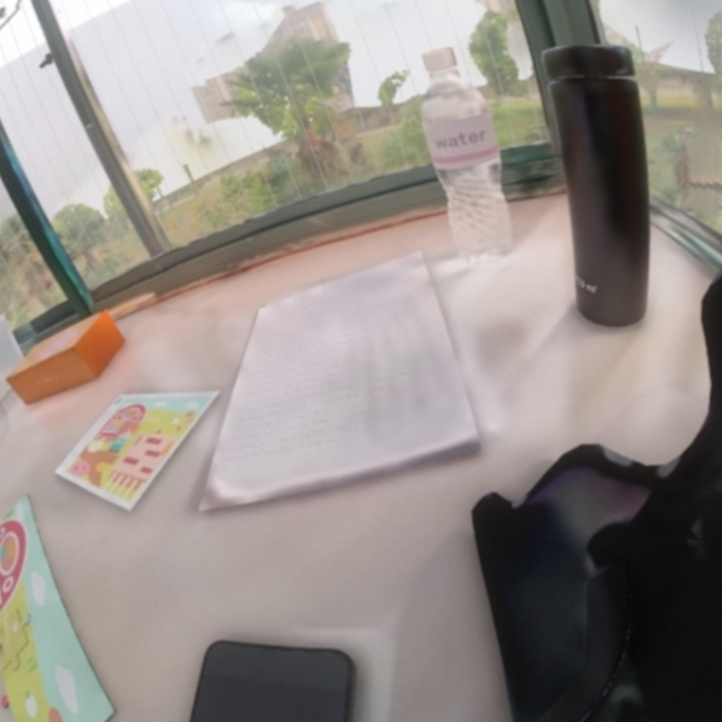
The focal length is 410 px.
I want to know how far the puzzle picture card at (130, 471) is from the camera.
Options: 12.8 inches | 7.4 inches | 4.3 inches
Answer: 12.8 inches
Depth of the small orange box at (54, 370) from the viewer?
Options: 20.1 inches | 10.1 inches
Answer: 20.1 inches
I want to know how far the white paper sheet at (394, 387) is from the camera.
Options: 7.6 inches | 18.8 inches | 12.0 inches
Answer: 12.0 inches
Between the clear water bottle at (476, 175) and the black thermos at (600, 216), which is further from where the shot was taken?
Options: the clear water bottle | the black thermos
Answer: the clear water bottle
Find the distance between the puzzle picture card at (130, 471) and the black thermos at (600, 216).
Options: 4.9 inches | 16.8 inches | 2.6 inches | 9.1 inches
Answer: 16.8 inches
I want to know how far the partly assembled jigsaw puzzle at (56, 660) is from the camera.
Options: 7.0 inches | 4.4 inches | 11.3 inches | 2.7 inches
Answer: 7.0 inches
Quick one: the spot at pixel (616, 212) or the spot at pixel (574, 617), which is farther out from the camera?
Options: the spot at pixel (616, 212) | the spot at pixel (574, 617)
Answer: the spot at pixel (616, 212)
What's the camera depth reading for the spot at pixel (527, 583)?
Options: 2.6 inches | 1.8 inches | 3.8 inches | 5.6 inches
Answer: 5.6 inches
